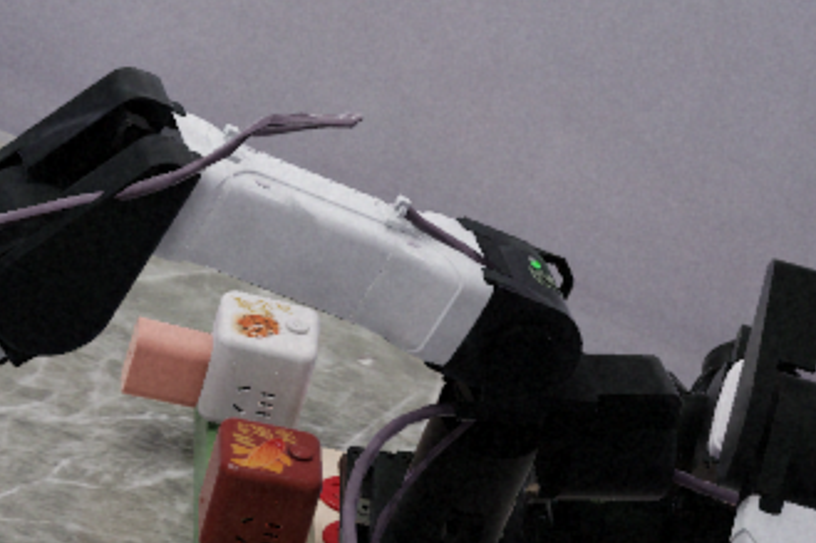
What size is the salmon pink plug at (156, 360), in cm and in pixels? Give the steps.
True span: about 4.6 cm
Edge pixels: (127, 353), (205, 373)
Span in pixels = sqrt((205 - 127)^2 + (373 - 353)^2) = 81 px
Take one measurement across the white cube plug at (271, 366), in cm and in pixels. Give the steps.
True span: about 5.8 cm
Edge pixels: (211, 353), (312, 376)
Span in pixels = sqrt((312 - 211)^2 + (376 - 353)^2) = 104 px
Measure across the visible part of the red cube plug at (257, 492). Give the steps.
True span: about 6.6 cm
Edge pixels: (203, 481), (317, 504)
Span in pixels = sqrt((317 - 203)^2 + (504 - 481)^2) = 116 px
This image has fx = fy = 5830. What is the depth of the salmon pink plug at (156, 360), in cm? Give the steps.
Distance from the camera = focal length * true span / span in pixels = 5830 * 4.6 / 81 = 331.1 cm
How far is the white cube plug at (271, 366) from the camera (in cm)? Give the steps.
Distance from the camera = focal length * true span / span in pixels = 5830 * 5.8 / 104 = 325.1 cm
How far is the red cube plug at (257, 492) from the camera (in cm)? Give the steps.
Distance from the camera = focal length * true span / span in pixels = 5830 * 6.6 / 116 = 331.7 cm
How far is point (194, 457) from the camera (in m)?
3.29
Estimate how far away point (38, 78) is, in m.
3.59
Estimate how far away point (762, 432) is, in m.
2.78
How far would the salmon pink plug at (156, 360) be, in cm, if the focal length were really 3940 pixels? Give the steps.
Distance from the camera = focal length * true span / span in pixels = 3940 * 4.6 / 81 = 223.8 cm
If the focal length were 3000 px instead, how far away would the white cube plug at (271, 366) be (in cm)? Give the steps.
Distance from the camera = focal length * true span / span in pixels = 3000 * 5.8 / 104 = 167.3 cm
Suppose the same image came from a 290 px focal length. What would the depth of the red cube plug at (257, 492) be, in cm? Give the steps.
Distance from the camera = focal length * true span / span in pixels = 290 * 6.6 / 116 = 16.5 cm
